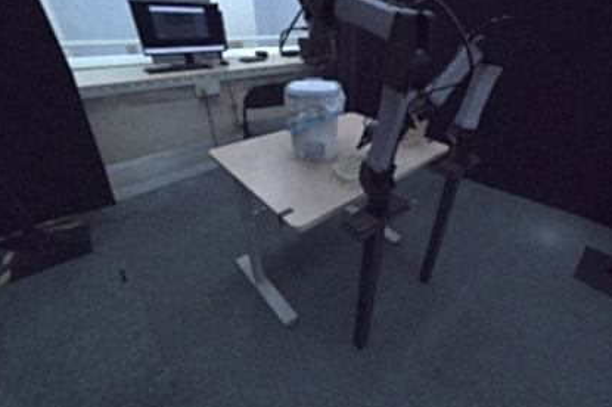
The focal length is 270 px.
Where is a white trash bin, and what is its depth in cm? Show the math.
Position in the image: (313, 142)
Opposite edges: (290, 138), (336, 138)
Size in pixels = 336 − 290 = 46 px
Physical size ≈ 16.4 cm
Depth = focal length × physical size ÷ size in pixels = 270 × 16.4 ÷ 46 = 96.3 cm
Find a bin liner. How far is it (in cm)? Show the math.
Position in the image: (313, 108)
Opposite edges: (284, 112), (343, 107)
Size in pixels = √((343 − 284)² + (112 − 107)²) = 59 px
Physical size ≈ 19.7 cm
Depth = focal length × physical size ÷ size in pixels = 270 × 19.7 ÷ 59 = 90.2 cm
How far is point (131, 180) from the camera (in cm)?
183.2
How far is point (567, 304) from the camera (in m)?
1.27
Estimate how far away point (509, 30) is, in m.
1.67
